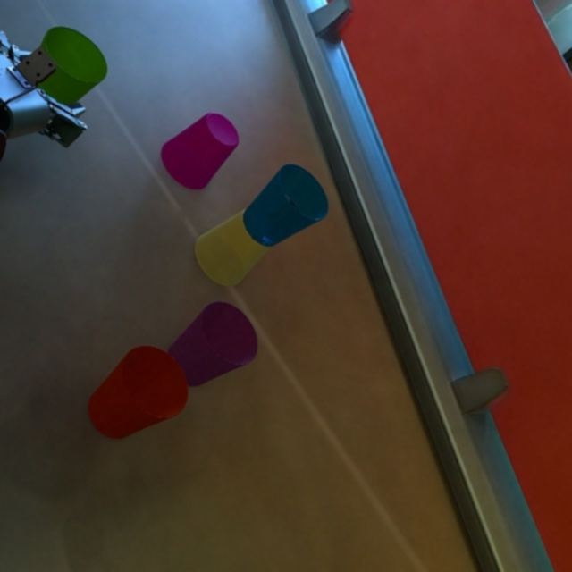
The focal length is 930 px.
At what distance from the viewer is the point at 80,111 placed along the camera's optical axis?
1.055 metres

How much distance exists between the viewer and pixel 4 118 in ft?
2.896

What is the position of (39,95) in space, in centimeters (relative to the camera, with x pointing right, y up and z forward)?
(-25.7, 19.9, 96.5)

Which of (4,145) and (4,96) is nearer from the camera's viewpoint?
(4,145)

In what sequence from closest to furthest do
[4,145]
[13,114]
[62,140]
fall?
[4,145] → [13,114] → [62,140]

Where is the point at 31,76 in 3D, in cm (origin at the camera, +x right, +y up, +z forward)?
(-26.2, 21.6, 95.3)

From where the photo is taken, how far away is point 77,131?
3.335 ft

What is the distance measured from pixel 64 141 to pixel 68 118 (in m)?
0.034

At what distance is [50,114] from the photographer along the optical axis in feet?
3.202

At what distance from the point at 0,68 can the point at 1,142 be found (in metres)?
0.206

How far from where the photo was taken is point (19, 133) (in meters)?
0.915

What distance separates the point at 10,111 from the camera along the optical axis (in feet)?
2.887

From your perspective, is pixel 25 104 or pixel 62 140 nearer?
pixel 25 104

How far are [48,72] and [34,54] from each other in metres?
0.024

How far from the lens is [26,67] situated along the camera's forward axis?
0.952 metres

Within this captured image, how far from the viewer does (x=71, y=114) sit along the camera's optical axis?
1.014 m

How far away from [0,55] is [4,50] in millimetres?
39
